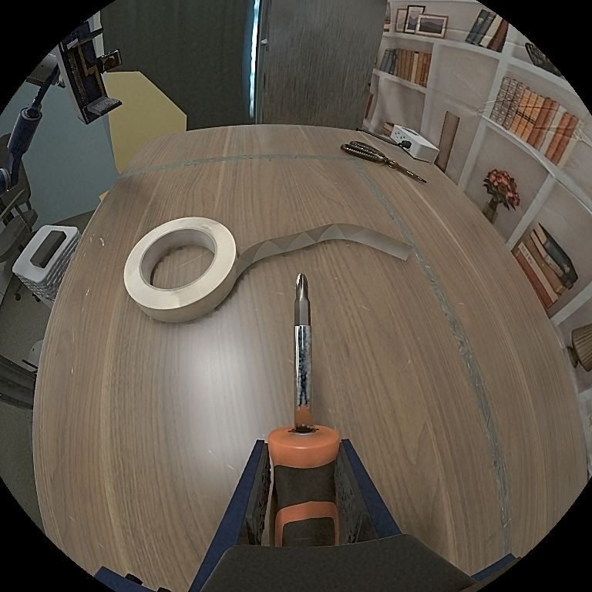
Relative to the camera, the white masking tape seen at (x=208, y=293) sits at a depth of 18.7 cm.
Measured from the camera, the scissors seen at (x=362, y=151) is 42.5 cm away.
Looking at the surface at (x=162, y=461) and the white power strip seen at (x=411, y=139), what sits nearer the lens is the surface at (x=162, y=461).
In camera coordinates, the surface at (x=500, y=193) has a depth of 31.6 cm.
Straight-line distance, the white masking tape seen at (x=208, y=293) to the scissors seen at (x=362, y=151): 43.8 cm.
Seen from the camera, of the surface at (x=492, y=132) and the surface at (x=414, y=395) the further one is the surface at (x=492, y=132).
